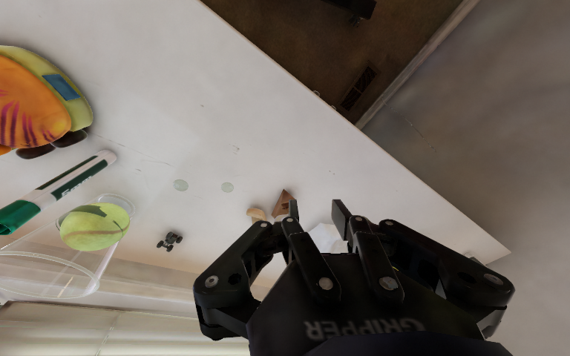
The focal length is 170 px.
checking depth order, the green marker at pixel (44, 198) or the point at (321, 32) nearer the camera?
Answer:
The green marker at pixel (44, 198)
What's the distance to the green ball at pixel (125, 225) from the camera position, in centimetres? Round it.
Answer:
Approx. 24 centimetres
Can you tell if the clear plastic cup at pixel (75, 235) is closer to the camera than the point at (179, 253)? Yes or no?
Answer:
Yes
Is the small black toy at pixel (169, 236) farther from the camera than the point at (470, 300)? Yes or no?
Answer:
Yes
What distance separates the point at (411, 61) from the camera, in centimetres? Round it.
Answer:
Approx. 114 centimetres
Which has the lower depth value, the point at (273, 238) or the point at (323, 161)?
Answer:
The point at (273, 238)
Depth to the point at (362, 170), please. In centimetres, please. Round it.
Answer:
Approx. 27 centimetres
